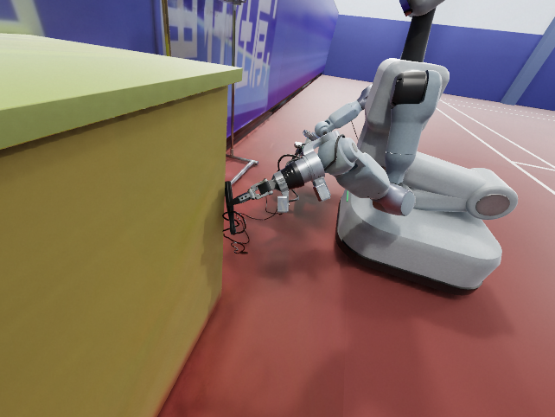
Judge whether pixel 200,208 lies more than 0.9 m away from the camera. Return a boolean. false
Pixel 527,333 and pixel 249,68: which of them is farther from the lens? pixel 249,68
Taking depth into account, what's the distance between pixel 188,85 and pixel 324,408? 0.836 m
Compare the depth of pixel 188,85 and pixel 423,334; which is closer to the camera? pixel 188,85
